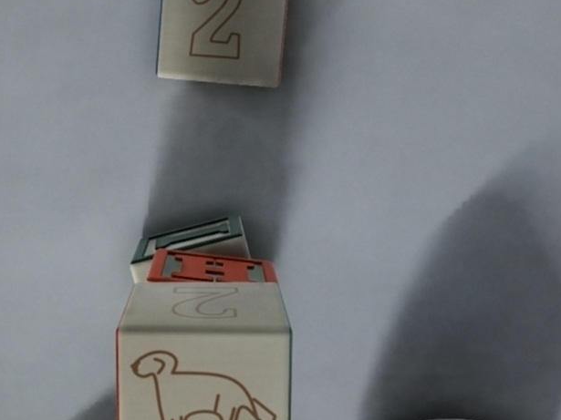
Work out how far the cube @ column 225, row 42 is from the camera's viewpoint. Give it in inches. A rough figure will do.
7 in
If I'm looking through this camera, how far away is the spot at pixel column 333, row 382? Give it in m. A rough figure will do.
0.24 m
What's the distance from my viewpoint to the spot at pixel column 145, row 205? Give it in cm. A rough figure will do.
22 cm
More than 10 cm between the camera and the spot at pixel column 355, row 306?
yes
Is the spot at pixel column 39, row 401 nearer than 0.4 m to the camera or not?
yes
